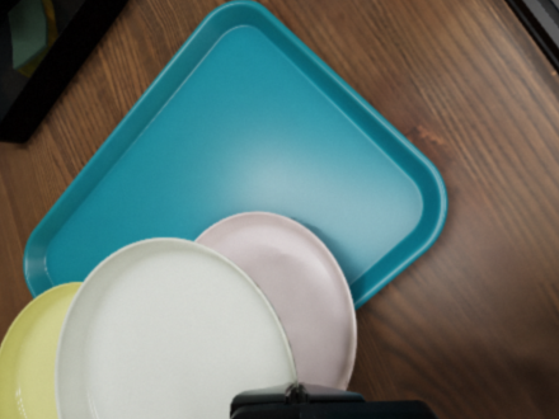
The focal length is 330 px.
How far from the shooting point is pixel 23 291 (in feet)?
1.44

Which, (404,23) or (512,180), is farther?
(404,23)

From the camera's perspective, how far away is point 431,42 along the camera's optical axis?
0.27 m

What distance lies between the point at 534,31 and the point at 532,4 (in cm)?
1.8

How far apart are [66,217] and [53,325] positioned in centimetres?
12.2

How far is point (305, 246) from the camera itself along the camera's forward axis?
279mm

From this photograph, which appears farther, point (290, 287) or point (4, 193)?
point (4, 193)

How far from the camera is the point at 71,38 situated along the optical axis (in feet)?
1.27

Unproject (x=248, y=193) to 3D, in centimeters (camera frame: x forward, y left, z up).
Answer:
(31.7, 2.9, 1.5)

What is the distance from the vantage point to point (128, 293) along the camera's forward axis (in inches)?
9.91

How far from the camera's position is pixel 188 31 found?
365 mm

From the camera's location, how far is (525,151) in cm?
23.4

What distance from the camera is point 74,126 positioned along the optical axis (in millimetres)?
424

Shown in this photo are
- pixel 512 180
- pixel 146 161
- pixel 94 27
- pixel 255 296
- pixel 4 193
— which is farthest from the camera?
pixel 4 193

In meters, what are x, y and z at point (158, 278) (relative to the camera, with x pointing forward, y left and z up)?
(0.243, 0.087, -0.050)

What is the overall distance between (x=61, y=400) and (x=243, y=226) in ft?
0.60

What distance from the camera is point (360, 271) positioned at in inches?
10.64

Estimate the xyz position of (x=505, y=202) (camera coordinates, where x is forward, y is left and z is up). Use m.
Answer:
(0.236, -0.166, 0.005)

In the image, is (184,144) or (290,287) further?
(184,144)

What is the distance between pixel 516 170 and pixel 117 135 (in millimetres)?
378

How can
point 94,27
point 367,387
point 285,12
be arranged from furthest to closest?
point 94,27
point 285,12
point 367,387

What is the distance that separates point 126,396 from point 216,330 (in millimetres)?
90

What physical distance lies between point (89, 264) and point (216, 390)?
253 millimetres
